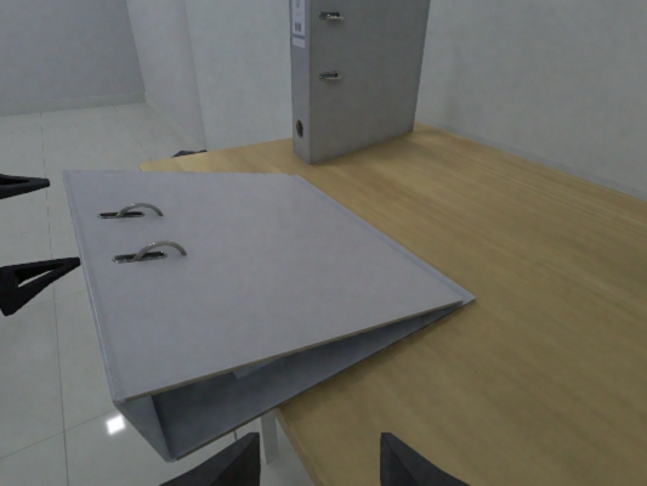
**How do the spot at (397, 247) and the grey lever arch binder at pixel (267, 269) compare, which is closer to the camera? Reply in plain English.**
Pretty sure it's the grey lever arch binder at pixel (267, 269).

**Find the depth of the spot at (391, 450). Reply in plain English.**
Depth: 0.090 metres.

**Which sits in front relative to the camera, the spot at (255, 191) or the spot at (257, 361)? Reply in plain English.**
The spot at (257, 361) is nearer the lens.

